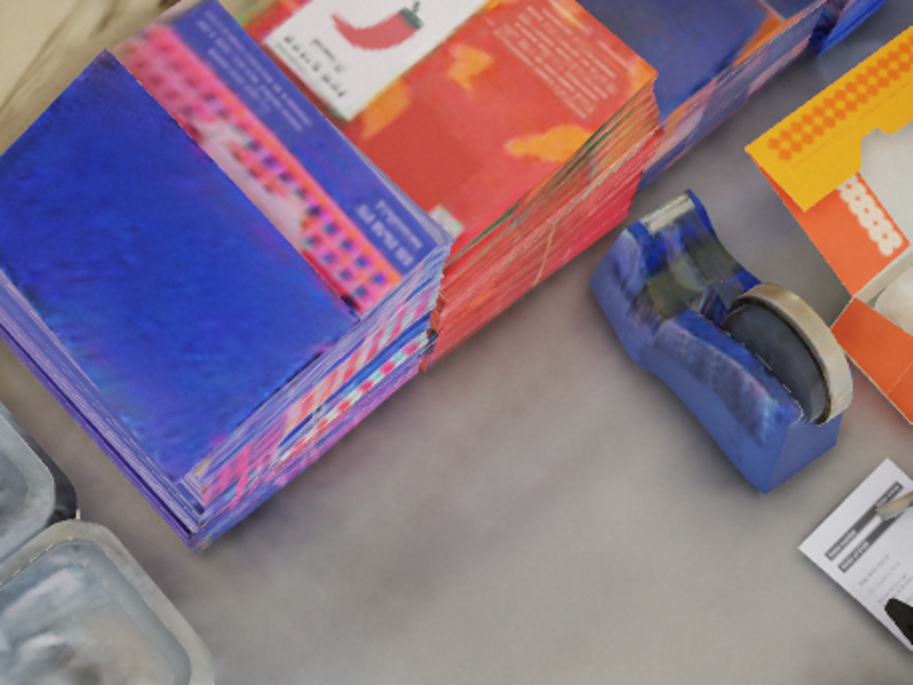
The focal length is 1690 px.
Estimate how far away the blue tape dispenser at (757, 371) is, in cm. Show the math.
Physical size: about 17.6 cm
Endpoints: (622, 230), (832, 448)
Size in the image = sqrt((832 - 622)^2 + (448 - 230)^2) = 303 px
Distance = focal length * physical size / size in the image = 1690 * 17.6 / 303 = 98.2 cm
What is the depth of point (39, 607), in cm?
87.0
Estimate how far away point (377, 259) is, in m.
0.781
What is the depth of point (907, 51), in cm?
99.4
